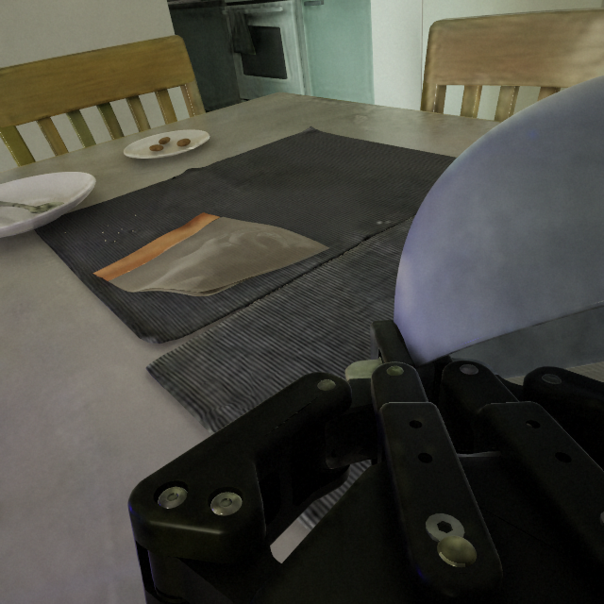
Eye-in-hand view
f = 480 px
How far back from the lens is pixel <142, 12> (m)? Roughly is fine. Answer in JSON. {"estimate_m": 1.58}
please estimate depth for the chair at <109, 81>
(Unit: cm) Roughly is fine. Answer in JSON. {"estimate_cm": 98}
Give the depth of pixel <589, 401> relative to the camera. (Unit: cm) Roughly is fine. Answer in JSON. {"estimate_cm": 11}
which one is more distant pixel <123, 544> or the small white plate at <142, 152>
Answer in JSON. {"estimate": "small white plate at <142, 152>"}
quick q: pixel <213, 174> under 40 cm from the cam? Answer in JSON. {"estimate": false}
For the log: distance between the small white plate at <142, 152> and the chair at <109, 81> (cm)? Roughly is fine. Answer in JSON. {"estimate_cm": 31}
